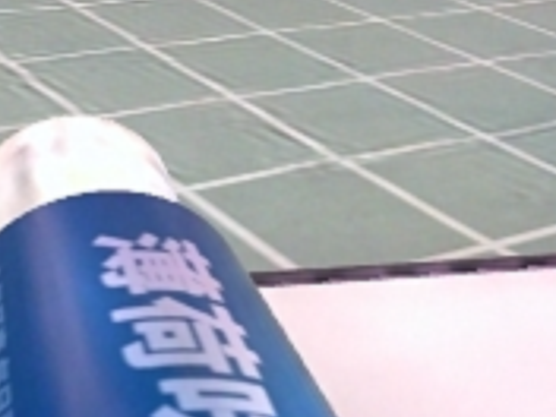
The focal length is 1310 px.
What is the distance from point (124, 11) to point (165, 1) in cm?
1.8

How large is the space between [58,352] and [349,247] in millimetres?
121

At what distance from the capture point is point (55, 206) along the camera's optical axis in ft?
0.459

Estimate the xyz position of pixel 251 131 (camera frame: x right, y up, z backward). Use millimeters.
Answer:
(-6, 17, -289)

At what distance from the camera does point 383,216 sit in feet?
0.815

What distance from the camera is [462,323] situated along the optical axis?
0.638 feet

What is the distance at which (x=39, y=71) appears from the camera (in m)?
0.321

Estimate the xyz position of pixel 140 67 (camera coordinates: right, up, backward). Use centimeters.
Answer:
(-3.4, 3.5, -32.8)

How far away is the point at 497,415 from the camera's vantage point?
0.561ft

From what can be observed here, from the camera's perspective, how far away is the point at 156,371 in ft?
0.370

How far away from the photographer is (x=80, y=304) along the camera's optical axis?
0.123 meters

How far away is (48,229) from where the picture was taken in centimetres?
13.6

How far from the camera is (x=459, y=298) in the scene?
0.202 m

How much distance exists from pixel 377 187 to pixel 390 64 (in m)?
0.088

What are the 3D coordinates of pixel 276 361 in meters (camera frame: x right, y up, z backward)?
(0.000, -0.014, -0.121)
